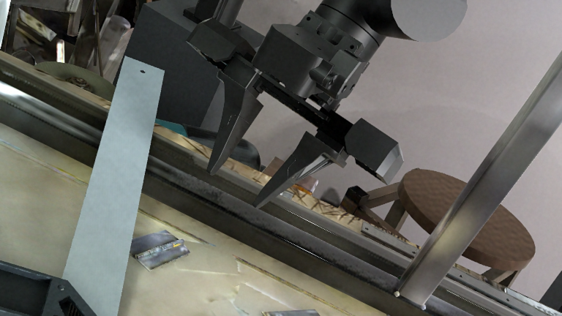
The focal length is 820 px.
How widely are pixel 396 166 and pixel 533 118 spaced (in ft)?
0.361

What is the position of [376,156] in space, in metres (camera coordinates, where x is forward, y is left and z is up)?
(0.591, -0.068, 0.001)

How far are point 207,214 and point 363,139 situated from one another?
0.154 metres

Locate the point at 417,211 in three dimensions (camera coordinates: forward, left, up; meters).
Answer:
(1.304, -0.216, -0.084)

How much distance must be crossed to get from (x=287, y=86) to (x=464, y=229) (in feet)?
0.577

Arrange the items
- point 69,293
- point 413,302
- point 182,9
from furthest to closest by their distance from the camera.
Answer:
point 182,9 > point 413,302 > point 69,293

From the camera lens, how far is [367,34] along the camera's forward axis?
61.8 cm

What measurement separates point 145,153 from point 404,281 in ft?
0.764

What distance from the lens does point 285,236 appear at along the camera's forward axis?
670 millimetres

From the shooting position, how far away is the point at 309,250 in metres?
0.668

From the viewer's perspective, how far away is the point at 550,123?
55.6 centimetres

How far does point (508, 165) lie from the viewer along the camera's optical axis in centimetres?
58.1

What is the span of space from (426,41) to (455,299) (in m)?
0.248

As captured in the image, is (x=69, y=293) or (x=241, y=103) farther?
(x=241, y=103)

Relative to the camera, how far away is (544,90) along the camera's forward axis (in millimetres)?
545

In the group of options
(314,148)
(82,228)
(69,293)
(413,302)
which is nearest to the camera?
(69,293)

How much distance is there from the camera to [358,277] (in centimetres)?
66.7

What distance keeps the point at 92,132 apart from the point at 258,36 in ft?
1.719

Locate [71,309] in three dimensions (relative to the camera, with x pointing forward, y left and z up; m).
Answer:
(0.509, 0.129, -0.094)

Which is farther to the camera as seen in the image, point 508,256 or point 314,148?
point 508,256

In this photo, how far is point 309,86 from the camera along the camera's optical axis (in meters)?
0.565

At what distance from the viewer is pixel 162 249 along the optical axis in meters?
0.620

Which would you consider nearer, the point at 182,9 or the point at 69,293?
the point at 69,293
